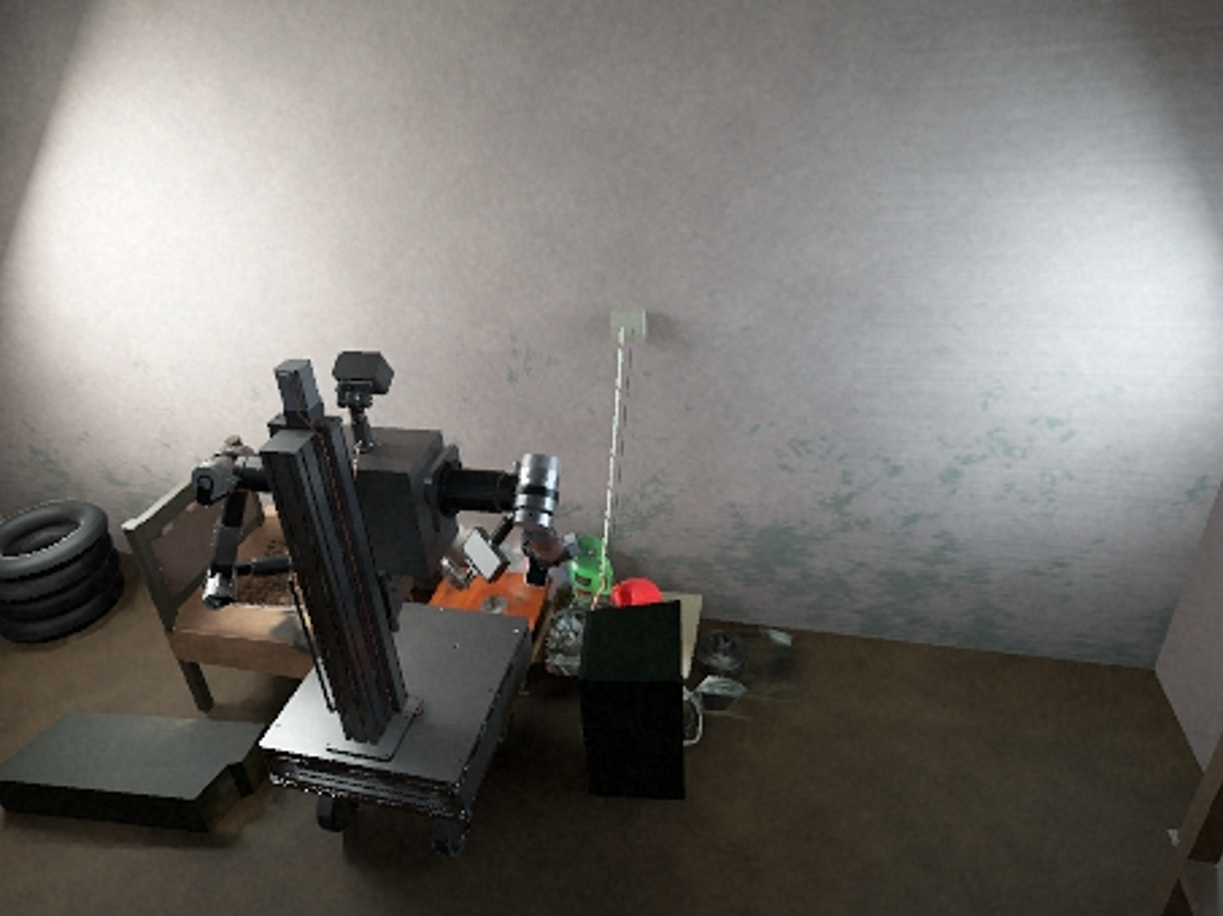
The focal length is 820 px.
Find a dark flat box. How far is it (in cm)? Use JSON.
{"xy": [193, 793], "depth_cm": 212.6}
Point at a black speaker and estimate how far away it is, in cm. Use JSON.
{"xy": [646, 663], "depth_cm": 198.6}
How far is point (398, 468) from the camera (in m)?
1.72
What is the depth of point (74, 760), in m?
2.25
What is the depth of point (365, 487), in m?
1.76
